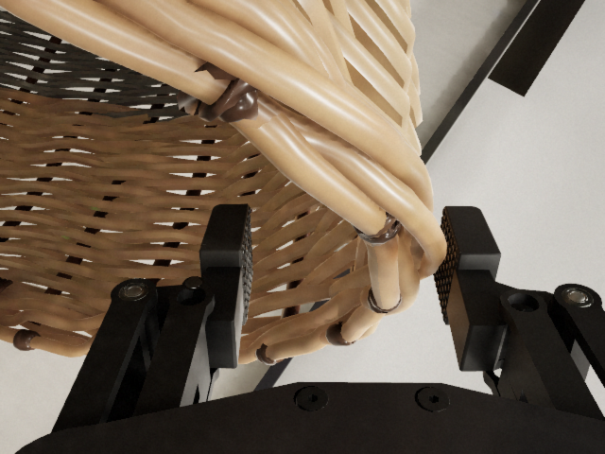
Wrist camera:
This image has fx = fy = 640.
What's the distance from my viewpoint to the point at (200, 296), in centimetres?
Close to 11.2cm.
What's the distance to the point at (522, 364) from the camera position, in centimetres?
The depth is 10.1cm.
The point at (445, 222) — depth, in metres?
0.131m from the camera.
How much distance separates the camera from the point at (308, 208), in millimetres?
Looks like 215mm.
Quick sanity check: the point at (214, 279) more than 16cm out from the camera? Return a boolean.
False
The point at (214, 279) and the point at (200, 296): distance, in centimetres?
They're about 0.6cm apart.
